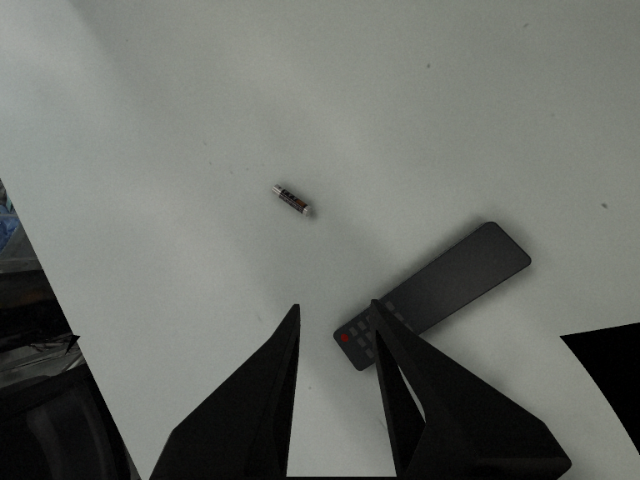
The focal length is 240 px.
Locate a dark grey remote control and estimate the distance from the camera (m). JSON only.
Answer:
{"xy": [457, 284], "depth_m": 0.172}

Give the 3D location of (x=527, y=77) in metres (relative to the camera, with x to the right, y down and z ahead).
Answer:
(0.146, -0.114, 0.168)

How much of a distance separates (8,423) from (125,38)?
1120mm

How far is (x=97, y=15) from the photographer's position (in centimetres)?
32.9

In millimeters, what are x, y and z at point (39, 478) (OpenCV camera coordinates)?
(-814, 693, 693)

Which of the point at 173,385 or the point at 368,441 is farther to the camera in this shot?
the point at 173,385

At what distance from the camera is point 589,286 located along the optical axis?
0.158 m

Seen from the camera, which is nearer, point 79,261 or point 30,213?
point 79,261

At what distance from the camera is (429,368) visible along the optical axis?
68mm

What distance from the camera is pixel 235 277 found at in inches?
10.09

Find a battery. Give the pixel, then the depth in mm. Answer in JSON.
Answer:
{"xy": [299, 205], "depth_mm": 218}

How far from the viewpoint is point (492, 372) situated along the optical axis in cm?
17.8

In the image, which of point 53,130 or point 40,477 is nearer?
point 53,130

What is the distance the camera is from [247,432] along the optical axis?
5.2cm

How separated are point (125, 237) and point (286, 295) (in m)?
0.245

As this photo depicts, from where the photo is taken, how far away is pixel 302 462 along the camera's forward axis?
9.14 inches

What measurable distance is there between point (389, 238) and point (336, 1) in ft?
0.715

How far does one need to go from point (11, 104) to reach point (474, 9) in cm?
69.2

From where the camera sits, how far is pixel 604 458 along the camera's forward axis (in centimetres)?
15.7
